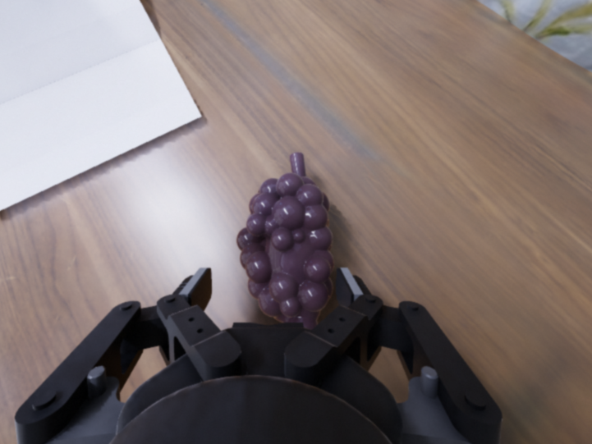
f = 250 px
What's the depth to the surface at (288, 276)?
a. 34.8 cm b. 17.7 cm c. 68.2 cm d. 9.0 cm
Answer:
b. 17.7 cm
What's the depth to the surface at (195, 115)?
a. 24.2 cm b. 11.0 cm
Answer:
a. 24.2 cm
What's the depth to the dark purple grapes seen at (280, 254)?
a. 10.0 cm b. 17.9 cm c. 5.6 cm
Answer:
b. 17.9 cm
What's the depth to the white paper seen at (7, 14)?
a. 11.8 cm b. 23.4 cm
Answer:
b. 23.4 cm
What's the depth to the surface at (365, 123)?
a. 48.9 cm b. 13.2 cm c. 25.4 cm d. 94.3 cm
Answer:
c. 25.4 cm
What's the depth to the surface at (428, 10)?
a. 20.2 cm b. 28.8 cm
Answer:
b. 28.8 cm
